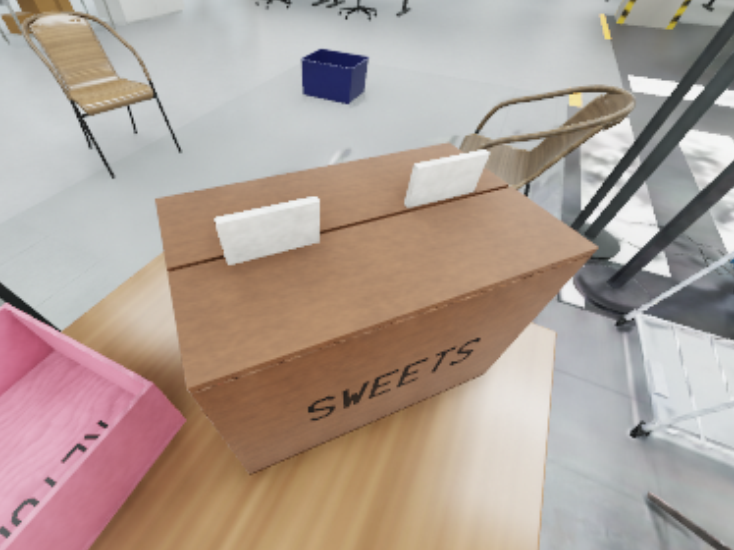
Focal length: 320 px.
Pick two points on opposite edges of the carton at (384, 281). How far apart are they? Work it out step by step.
True size ≈ 15.1 cm
Edge pixels: (361, 159), (409, 406)
Size in the image = sqrt((409 - 361)^2 + (406 - 159)^2) = 252 px
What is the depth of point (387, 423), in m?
0.210
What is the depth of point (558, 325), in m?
1.395
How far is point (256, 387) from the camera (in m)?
0.112
